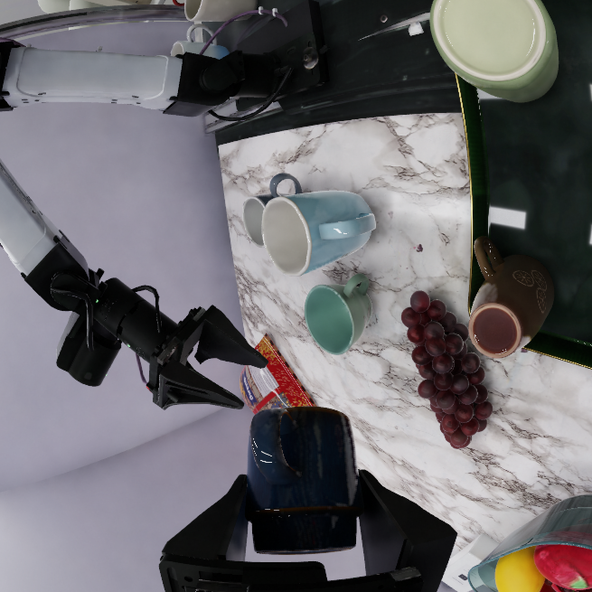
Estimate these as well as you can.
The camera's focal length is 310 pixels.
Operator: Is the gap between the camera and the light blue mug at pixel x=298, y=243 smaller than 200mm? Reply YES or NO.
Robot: NO.
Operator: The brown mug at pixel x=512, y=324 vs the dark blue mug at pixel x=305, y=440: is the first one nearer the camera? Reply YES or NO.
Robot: NO.
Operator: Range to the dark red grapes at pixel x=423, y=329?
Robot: 291mm.
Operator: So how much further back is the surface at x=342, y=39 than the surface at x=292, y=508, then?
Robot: 148mm.
